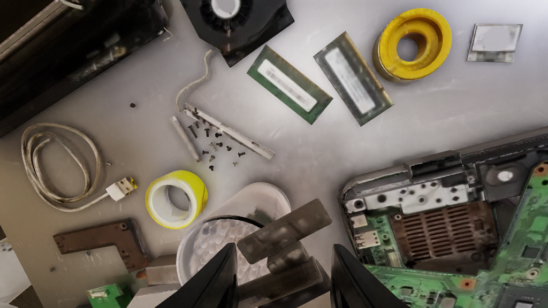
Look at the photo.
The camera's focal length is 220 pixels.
the metal hinge depth (from camera) (m): 0.084
the yellow white tape roll at (160, 201) depth (from camera) (m): 0.199
the small grey square depth (from camera) (m): 0.148
the green ram stick at (281, 87) depth (from camera) (m): 0.174
